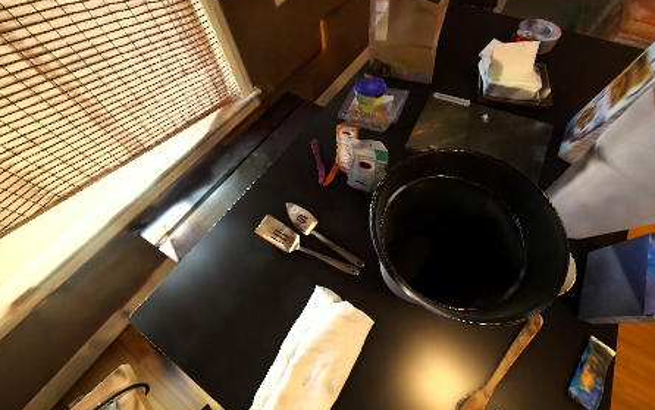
Give the depth of the surface at (153, 379) relative to the camera. No need to be exact. 115 cm.
I need to know: is the surface at (256, 257) nearer the camera than the black bin at (494, 257) is? No.
What's the depth to the folded white towel at (284, 397)? No need to be exact. 42 cm.
So how far is the surface at (153, 379) from the upright box at (620, 294)? No need to be exact. 172 cm.
If I'm looking through this camera, how far away is the surface at (339, 387)? No need to be exact. 44 cm.
Distance between the black bin at (494, 257) and the snack bar at (595, 354) please
No need to be exact. 31 cm.
